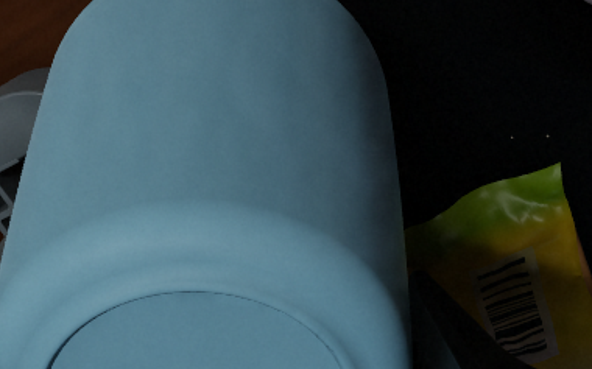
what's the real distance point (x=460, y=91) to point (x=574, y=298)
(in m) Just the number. 0.064
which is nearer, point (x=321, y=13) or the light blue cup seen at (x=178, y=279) light blue cup seen at (x=178, y=279)
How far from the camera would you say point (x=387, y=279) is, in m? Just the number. 0.105
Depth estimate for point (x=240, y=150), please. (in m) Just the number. 0.105
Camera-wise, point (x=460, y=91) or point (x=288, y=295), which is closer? point (x=288, y=295)
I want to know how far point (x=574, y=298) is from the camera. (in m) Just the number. 0.227
